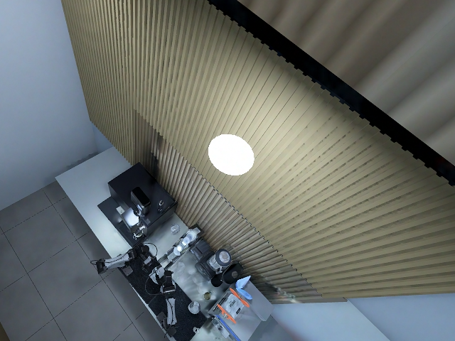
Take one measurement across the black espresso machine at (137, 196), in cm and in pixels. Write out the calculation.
Real span ~ 62.3 cm
Edge pixels: (118, 174), (160, 224)
Span in the image = sqrt((160 - 118)**2 + (224 - 174)**2) = 65 px
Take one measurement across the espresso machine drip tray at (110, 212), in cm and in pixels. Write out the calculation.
Real span ~ 55.6 cm
Edge pixels: (103, 201), (139, 242)
Span in the image = sqrt((139 - 103)**2 + (242 - 201)**2) = 55 px
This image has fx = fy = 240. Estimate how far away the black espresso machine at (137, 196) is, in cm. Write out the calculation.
Distance = focal length * real span / span in the image = 240 * 62.3 / 65 = 230.0 cm
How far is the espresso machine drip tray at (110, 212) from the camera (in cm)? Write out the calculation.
Distance = focal length * real span / span in the image = 240 * 55.6 / 55 = 242.6 cm
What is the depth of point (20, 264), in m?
2.831
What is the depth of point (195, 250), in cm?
229.2
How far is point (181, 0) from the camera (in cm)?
102.6
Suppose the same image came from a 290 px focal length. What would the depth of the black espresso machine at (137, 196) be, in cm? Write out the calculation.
Distance = focal length * real span / span in the image = 290 * 62.3 / 65 = 278.0 cm
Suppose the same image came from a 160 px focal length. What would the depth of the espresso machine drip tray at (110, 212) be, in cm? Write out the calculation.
Distance = focal length * real span / span in the image = 160 * 55.6 / 55 = 161.7 cm
